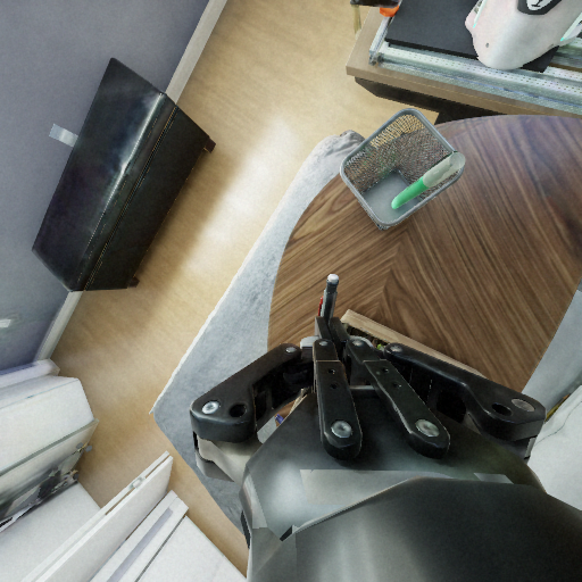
### How far away from the viewer does the propelling pencil at <330, 292> sit? Tell me briefly.
14.8 centimeters, roughly.

### Is the bench at <144, 161> nearer the camera than the green highlighter at <415, 190>, or is it the reverse? Tell me briefly.
The green highlighter is closer.

### Taking 28 centimeters as the threshold, is the mesh basket at <371, 198> beyond it from the camera? Return a boolean.
true

### How far is the surface at <473, 150> from where the picture was taken? Tell me briefly.
Maybe 31.9 centimeters.

### Depth of the surface at <324, 179> from the viewer? Tell me briefly.
I'd say 85.0 centimeters.

### What's the depth of the surface at <77, 126> in this frame? Tell me briefly.
It's about 126.9 centimeters away.

### Guess how far the surface at <76, 152> is from the lens. Tell me briefly.
I'd estimate 125.4 centimeters.

